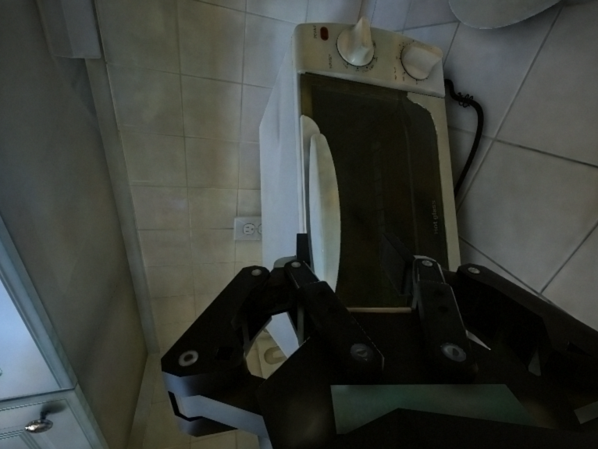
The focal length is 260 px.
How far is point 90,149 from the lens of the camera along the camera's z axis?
0.45 meters

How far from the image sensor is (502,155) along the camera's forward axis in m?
0.26

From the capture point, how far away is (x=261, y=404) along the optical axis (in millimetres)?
65

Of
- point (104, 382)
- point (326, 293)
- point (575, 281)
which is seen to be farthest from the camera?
point (104, 382)

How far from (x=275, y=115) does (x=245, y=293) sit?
11.43 inches

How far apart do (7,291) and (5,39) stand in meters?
0.26

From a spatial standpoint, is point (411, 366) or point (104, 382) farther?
point (104, 382)

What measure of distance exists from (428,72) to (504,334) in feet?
0.95

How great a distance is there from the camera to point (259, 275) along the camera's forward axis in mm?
115

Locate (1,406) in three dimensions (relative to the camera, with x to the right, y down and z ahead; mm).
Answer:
(-415, 254, 360)

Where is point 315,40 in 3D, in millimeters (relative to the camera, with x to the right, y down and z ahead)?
(16, -181, 255)

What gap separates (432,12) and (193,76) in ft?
1.31

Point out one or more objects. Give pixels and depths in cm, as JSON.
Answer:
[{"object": "black cord", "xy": [479, 130], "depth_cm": 28.0}]

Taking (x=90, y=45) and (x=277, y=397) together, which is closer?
(x=277, y=397)

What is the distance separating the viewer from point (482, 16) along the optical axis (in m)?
0.26

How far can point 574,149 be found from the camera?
0.689 ft

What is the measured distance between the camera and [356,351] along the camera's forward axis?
2.80 inches

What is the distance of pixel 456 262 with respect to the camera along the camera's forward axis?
27.8 centimetres
